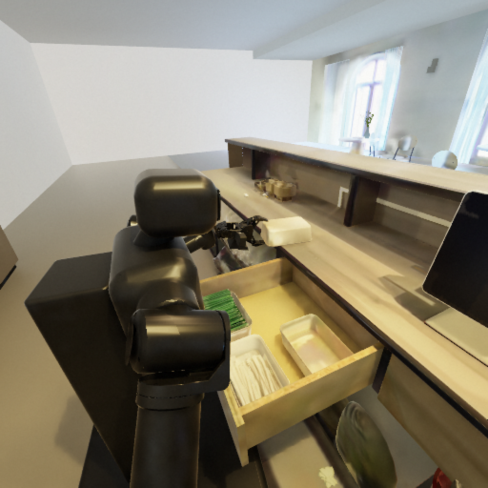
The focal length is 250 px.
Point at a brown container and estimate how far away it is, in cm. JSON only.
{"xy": [279, 189], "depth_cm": 164.7}
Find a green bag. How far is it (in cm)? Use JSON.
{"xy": [365, 435], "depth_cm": 86.1}
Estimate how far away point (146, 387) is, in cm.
32.8
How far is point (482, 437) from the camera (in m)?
0.50
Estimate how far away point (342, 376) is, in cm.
68.0
